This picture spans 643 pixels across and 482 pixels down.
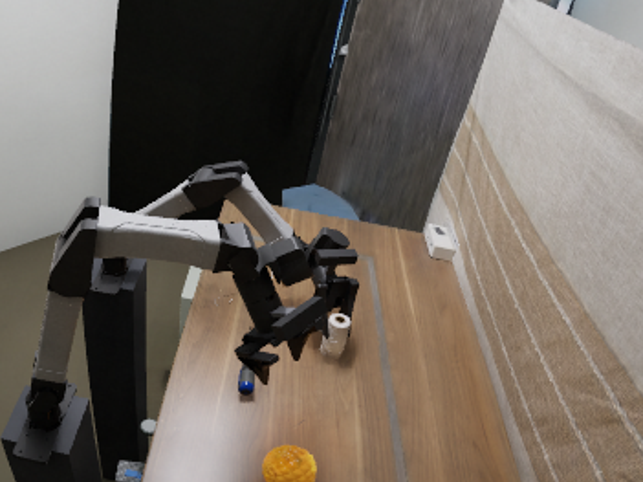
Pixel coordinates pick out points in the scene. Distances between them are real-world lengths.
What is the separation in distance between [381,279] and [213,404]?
0.667 meters

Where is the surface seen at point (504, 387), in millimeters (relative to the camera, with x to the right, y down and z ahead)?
(419, 333, 1209)

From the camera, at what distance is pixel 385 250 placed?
5.620 feet

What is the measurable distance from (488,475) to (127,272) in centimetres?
98.0

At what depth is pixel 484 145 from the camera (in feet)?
5.238

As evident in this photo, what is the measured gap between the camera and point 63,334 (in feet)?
2.695

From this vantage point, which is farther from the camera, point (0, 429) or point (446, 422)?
point (0, 429)

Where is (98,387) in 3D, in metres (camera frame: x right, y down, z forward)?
(-0.646, 0.418, 1.498)

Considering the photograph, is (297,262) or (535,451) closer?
(297,262)

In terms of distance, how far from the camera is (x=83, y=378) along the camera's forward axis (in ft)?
6.920

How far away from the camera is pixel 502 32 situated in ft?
5.084

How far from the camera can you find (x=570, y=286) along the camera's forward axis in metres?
1.008

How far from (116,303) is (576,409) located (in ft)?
3.512

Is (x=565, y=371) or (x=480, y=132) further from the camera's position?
(x=480, y=132)

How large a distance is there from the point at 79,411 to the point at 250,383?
344 millimetres

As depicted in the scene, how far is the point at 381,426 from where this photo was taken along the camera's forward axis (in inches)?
43.62

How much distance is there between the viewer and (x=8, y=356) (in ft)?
6.881

